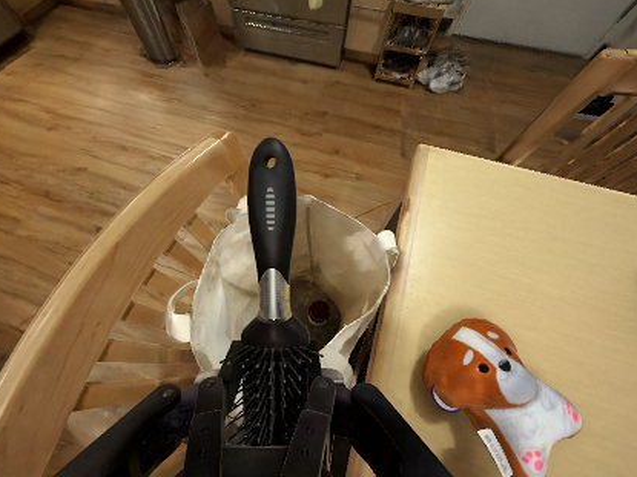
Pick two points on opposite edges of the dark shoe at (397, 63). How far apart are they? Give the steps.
Physical size ≈ 20.9 cm
Endpoints: (383, 62), (417, 66)
Apparent size = √((417 - 383)² + (66 - 62)²) = 34 px
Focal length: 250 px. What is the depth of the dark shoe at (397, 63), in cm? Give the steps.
Depth = focal length · physical size / apparent size = 250 · 20.9 / 34 = 153.7 cm
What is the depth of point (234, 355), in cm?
15.0
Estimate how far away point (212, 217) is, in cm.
127.2
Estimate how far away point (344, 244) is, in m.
0.419
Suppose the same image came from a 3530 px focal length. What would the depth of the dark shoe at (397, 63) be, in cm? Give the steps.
Depth = focal length · physical size / apparent size = 3530 · 20.9 / 34 = 2169.9 cm
